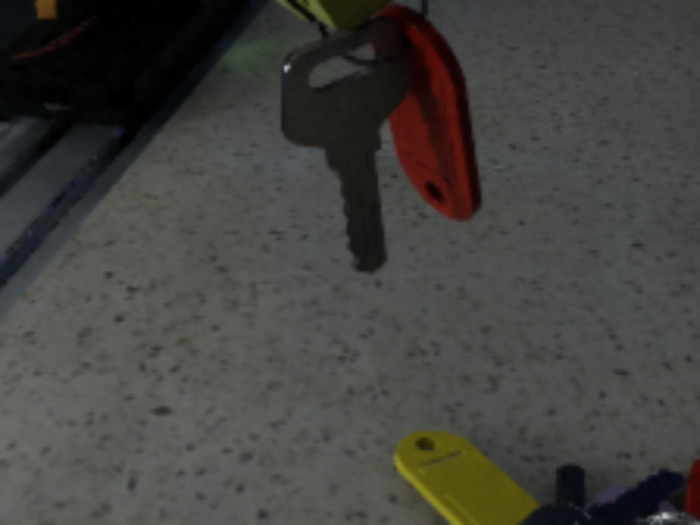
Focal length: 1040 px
Question: So how far away from us is the spot at pixel column 182, row 470 in this picture? (Unit: mm) Tell me briefly.
Answer: Roughly 268mm from the viewpoint.

Question: closer one? the red key tag at column 429, row 76 / the spot at pixel column 145, row 26
Tell me briefly.
Answer: The red key tag at column 429, row 76, I think.

Question: The spot at pixel column 398, row 298 further away than the spot at pixel column 676, row 95? Return a boolean.
Answer: false

Question: From this vantage point, how far off is the spot at pixel column 651, row 20? (Unit: mm) Answer in a sentence.
Answer: That's 553mm.

Question: distance camera the spot at pixel column 654, row 254
(Unit: mm) Tell me briefly.
Answer: Looks like 360mm.

Question: From where this photo was taken, how far away is the spot at pixel column 460, row 7? (Unit: mm) Tell me briefly.
Answer: 569mm.

